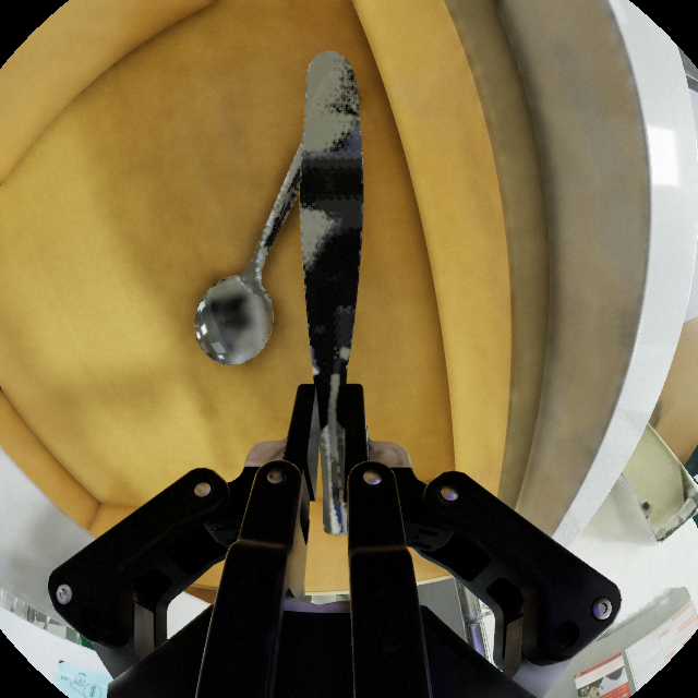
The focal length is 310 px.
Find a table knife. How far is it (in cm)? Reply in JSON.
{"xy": [326, 170], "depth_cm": 7.2}
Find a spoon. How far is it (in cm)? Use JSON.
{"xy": [242, 303], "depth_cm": 15.9}
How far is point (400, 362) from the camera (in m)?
0.184
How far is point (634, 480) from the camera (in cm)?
105.0
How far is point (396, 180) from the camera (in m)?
0.130
